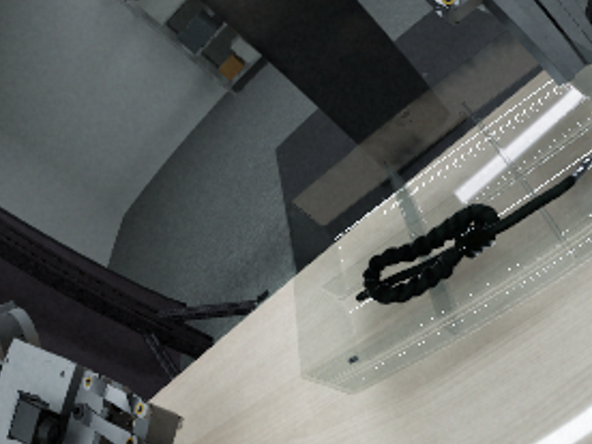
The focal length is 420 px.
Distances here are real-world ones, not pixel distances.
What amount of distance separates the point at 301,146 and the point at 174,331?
0.925m

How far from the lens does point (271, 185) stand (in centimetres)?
202.1

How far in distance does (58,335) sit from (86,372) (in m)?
1.516

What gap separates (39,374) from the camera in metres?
0.234

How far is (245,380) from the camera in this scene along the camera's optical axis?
29.4 cm

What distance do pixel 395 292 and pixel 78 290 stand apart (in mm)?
1390

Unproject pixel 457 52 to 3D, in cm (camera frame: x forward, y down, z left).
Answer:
(69.6, -31.9, -29.1)

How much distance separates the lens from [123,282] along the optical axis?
6.100ft

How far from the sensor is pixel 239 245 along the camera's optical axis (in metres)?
1.930

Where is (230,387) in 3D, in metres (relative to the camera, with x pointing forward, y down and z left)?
(0.304, 0.125, 0.053)

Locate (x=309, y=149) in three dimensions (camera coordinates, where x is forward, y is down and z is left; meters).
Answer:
(0.908, -0.158, -0.029)

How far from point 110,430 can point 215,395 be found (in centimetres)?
12.7

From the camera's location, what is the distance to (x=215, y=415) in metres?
0.300

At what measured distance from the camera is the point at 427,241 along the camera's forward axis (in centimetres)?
17.5

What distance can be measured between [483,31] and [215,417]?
2.466 feet

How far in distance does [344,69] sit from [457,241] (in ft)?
1.423

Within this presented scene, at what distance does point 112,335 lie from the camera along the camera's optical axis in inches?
65.31

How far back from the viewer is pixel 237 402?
288 mm
